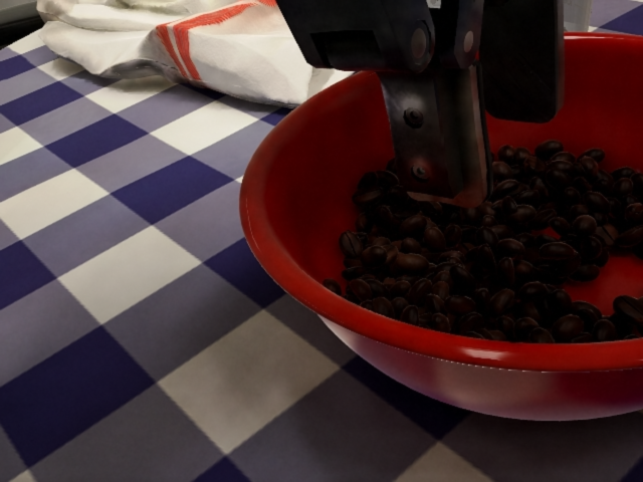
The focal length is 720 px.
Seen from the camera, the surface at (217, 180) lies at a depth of 32.1 cm.
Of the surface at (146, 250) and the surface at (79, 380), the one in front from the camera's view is the surface at (79, 380).
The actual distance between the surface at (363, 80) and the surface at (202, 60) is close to 15.0 cm.
